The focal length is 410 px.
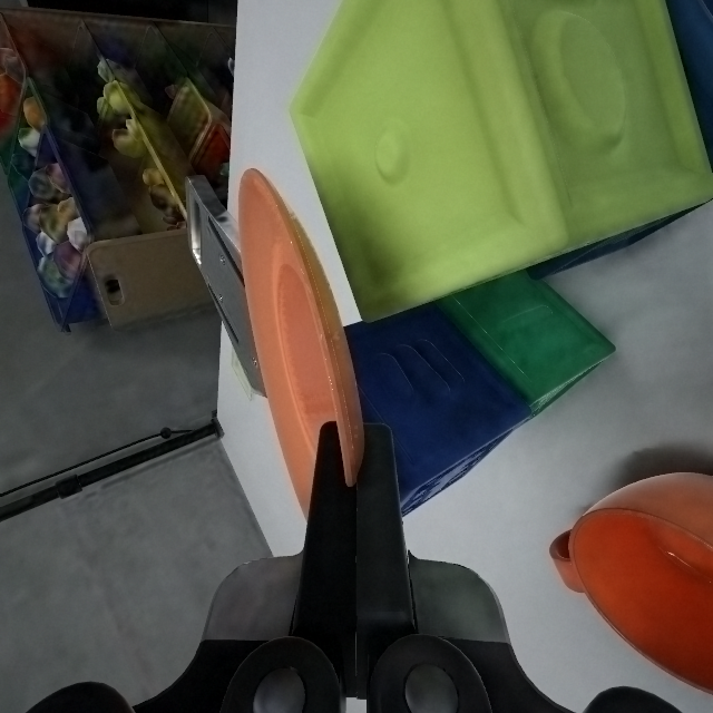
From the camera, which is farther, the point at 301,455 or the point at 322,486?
the point at 301,455

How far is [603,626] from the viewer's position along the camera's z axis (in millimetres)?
200

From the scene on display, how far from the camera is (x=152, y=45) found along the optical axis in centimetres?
129.1

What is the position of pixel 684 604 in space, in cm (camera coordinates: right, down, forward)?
(11.8, 8.9, 14.6)

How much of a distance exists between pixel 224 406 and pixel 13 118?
4.058 feet

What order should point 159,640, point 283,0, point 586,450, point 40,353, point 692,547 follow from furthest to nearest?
1. point 40,353
2. point 159,640
3. point 283,0
4. point 586,450
5. point 692,547

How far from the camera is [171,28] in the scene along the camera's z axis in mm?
1301

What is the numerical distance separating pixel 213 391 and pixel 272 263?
101.2 cm

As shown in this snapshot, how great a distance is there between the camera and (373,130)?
75 mm

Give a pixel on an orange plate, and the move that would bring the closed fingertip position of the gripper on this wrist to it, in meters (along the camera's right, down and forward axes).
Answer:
[273,263], offset (-0.024, -0.047, 0.033)

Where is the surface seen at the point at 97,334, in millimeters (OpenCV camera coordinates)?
(-667, -56, 1046)

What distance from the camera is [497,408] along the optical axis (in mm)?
126

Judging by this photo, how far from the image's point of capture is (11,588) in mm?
743

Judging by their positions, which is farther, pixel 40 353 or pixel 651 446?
pixel 40 353

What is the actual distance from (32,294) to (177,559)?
77.3cm

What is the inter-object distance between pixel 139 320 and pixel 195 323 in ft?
0.487

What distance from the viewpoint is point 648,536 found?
0.526 ft

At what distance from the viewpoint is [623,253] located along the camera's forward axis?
0.462 feet
